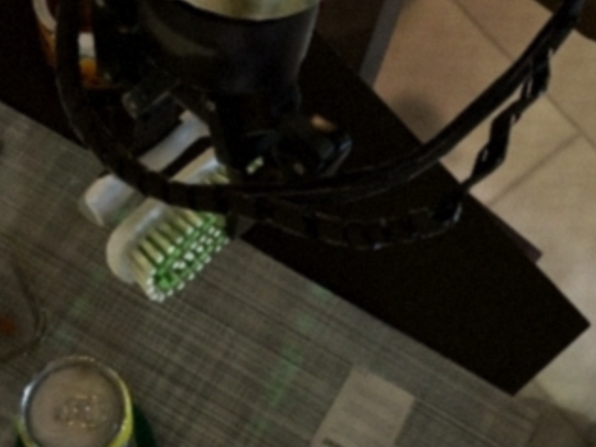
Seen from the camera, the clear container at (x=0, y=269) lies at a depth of 79.7 cm.
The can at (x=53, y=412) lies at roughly 62.6 cm from the camera.
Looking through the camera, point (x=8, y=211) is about 81.4 cm away.
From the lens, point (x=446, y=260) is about 83.6 cm away.
